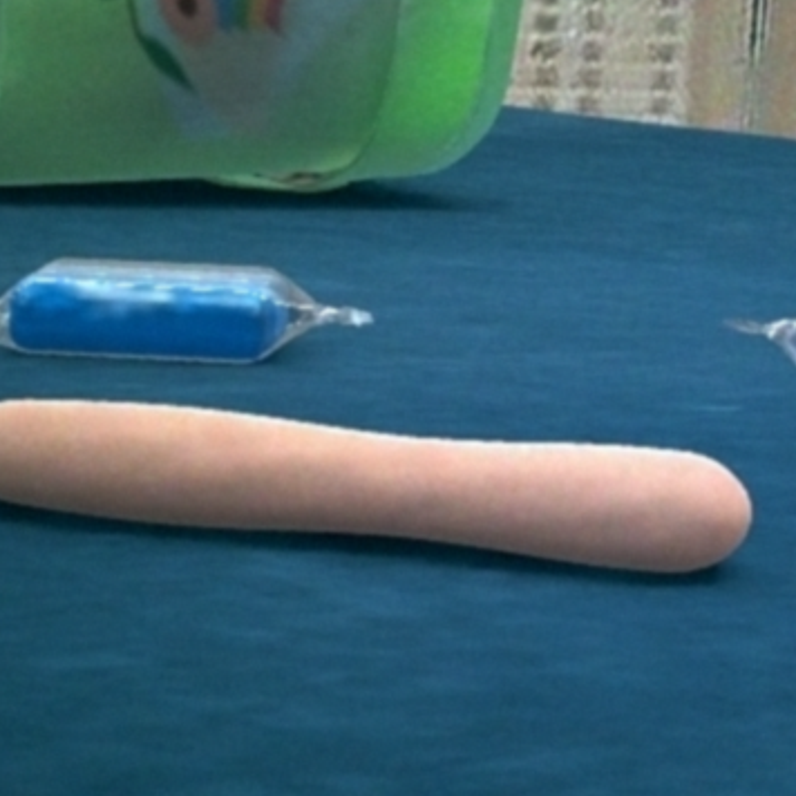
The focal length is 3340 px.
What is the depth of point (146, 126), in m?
0.756
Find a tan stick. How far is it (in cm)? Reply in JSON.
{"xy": [475, 493], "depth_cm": 34.0}
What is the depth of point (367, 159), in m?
0.796
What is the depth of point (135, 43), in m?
0.736
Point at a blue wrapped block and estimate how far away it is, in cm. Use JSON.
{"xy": [95, 320], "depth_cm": 48.2}
